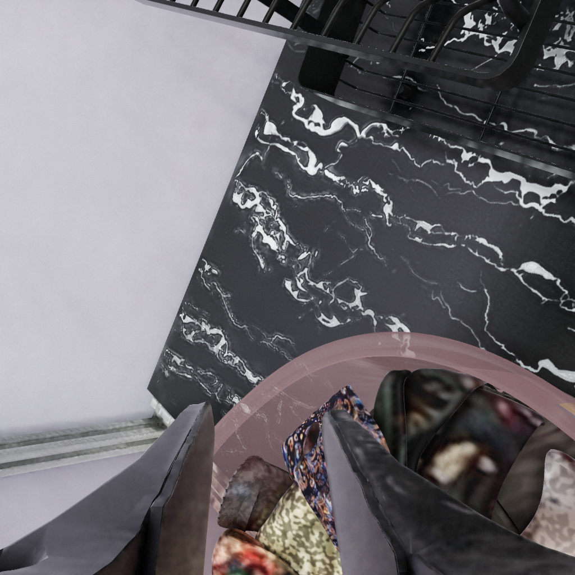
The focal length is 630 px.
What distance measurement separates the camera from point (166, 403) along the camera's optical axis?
0.73 meters

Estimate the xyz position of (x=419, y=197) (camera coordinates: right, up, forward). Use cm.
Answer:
(11.3, 7.6, 53.3)

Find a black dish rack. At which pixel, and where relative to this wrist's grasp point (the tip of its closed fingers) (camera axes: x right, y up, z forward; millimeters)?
(318, 60), offset (30, 212, 376)

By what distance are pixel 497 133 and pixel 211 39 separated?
0.29 meters

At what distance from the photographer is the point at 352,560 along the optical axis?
111 mm

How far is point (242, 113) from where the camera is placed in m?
0.67

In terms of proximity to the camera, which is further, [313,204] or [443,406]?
[313,204]

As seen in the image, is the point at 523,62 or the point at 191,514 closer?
the point at 191,514

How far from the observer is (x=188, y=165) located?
656 mm

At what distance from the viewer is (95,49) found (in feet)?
1.74

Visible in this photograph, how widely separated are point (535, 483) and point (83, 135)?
0.46 meters

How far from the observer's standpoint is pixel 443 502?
8.8cm

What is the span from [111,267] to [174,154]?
13.4 cm

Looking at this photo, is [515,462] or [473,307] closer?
[515,462]

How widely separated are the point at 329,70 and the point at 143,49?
170mm

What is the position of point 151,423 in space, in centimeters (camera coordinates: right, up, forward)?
(-17.0, -16.9, 78.1)

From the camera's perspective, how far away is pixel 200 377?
699 millimetres

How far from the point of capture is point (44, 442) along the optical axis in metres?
0.68
